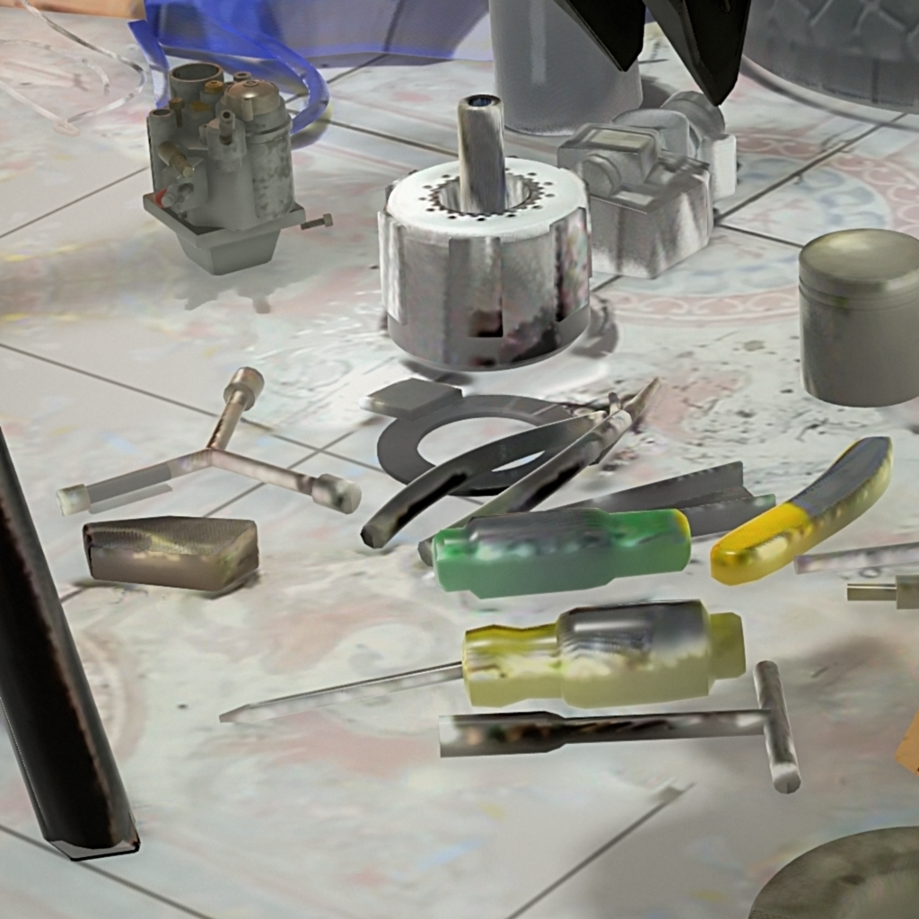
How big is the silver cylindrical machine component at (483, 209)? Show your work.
Real span ≈ 12.5 cm
Endpoints: (480, 94), (488, 371)
Span in pixels = √((488 - 480)² + (371 - 94)²) = 277 px
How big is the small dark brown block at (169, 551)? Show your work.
Real span ≈ 7.2 cm
Endpoints: (83, 547), (259, 556)
Span in pixels = √((259 - 83)² + (556 - 547)²) = 176 px
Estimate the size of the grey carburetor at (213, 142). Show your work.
Real span ≈ 10.3 cm
Endpoints: (202, 62), (233, 271)
Span in pixels = √((233 - 202)² + (271 - 62)²) = 211 px
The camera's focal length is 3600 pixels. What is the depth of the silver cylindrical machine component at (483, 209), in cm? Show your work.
Distance from the camera = focal length · real span / span in pixels = 3600 · 12.5 / 277 = 162.5 cm
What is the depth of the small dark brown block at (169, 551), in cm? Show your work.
Distance from the camera = focal length · real span / span in pixels = 3600 · 7.2 / 176 = 147.3 cm
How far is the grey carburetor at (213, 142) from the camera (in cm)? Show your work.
Distance from the camera = focal length · real span / span in pixels = 3600 · 10.3 / 211 = 175.7 cm
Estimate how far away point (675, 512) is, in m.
1.445
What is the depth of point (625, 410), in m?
1.569
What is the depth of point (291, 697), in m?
1.364
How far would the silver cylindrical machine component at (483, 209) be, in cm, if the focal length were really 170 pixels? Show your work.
Distance from the camera = focal length · real span / span in pixels = 170 · 12.5 / 277 = 7.7 cm
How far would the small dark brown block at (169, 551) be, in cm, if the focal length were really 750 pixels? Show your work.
Distance from the camera = focal length · real span / span in pixels = 750 · 7.2 / 176 = 30.7 cm
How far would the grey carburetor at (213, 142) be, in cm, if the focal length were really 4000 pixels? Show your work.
Distance from the camera = focal length · real span / span in pixels = 4000 · 10.3 / 211 = 195.3 cm
